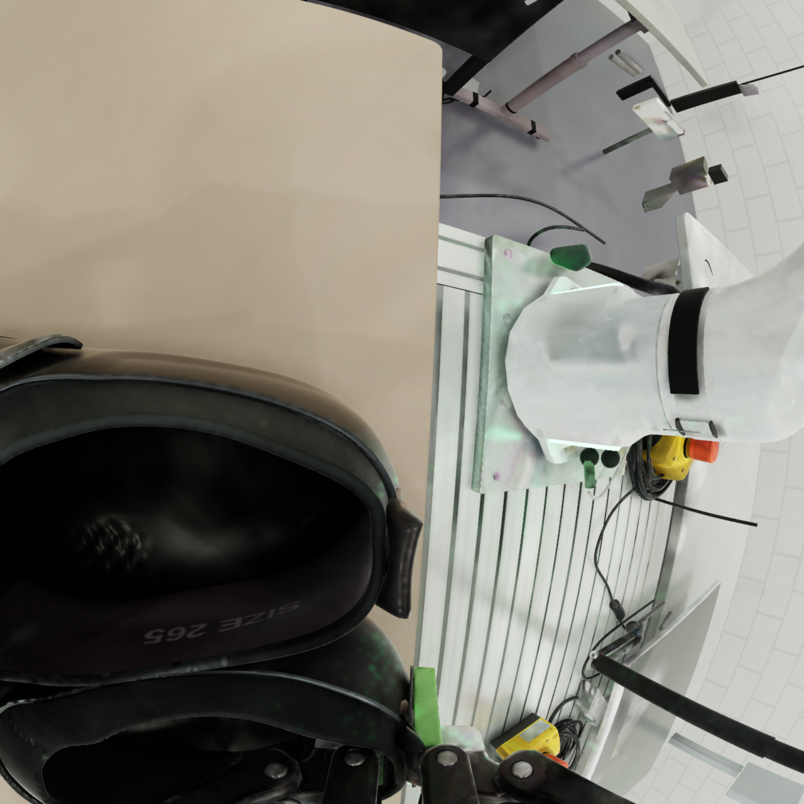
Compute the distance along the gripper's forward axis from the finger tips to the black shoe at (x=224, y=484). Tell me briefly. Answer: Looks like 0.3 inches.
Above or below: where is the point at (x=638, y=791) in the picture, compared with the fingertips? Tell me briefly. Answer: In the picture, the point at (x=638, y=791) is below the fingertips.
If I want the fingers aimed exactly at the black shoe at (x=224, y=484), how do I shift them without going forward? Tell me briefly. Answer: Just 2.2 inches left and 2.8 inches up.
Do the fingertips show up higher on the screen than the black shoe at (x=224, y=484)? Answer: No.
